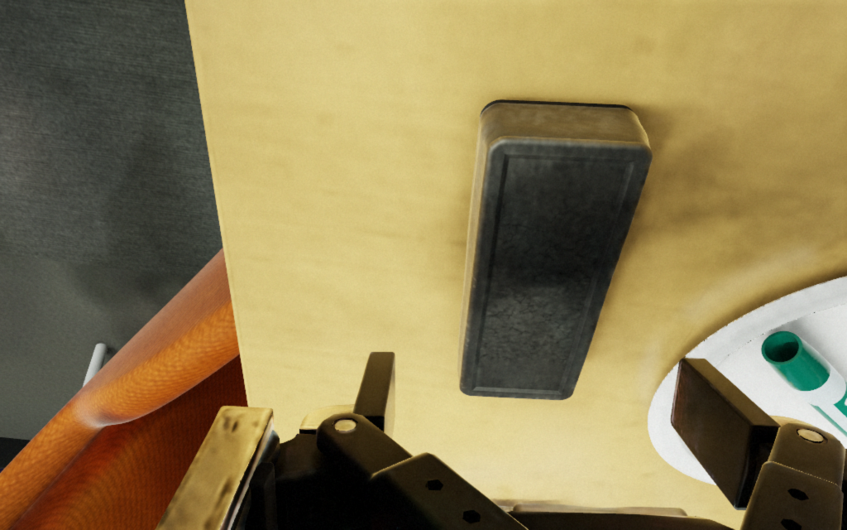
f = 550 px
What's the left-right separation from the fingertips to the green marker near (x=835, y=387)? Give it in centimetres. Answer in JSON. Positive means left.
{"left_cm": -13.9}
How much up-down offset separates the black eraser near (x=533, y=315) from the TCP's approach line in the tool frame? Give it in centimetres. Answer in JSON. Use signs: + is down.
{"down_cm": -0.2}
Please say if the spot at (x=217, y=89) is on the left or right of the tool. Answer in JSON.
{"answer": "left"}
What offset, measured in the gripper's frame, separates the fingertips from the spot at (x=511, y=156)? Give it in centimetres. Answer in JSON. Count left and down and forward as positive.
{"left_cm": 0.6, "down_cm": -6.4, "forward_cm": 1.1}
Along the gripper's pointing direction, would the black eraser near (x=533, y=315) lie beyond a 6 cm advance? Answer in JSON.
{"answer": false}
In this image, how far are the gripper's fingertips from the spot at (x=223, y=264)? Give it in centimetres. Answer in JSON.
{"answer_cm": 41.5}
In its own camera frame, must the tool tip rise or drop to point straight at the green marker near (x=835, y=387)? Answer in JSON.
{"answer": "down"}
